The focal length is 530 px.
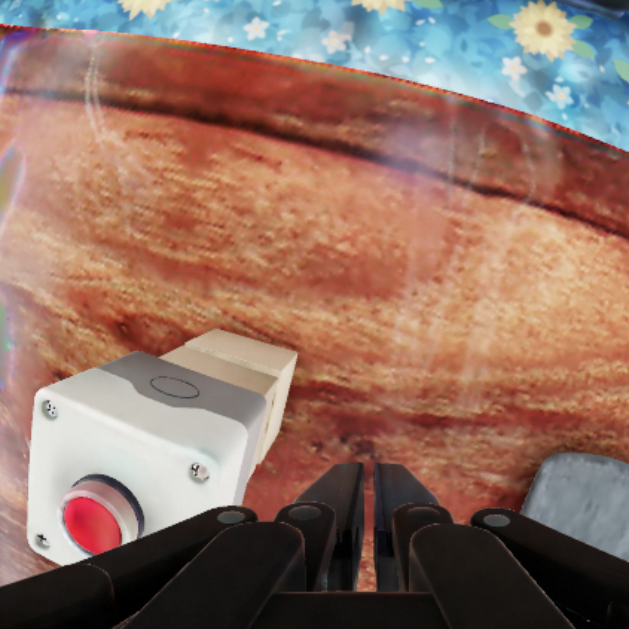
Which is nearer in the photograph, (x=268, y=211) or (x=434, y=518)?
(x=434, y=518)

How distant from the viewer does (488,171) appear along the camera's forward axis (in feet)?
1.075

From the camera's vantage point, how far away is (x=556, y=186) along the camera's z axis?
0.322 meters

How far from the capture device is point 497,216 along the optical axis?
1.084 feet

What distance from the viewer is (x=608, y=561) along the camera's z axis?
0.062 meters

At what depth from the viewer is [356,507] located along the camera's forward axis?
10.1 centimetres

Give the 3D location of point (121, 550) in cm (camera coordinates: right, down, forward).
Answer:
(-3.0, 3.6, 7.3)

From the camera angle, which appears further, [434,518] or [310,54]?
[310,54]

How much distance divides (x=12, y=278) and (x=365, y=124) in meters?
0.300

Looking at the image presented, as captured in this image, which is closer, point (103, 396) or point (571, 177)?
point (103, 396)

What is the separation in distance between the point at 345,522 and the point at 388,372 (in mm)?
262

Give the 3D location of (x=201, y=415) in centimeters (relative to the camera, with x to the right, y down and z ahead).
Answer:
(-4.2, 3.8, 19.2)

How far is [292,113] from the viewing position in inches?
13.37

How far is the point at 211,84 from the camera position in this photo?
0.344m

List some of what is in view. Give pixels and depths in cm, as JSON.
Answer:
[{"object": "beige block", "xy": [217, 342], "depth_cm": 32.5}]

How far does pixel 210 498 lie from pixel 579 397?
280mm

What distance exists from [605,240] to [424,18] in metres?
0.201

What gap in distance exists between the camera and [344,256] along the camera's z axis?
34.7cm
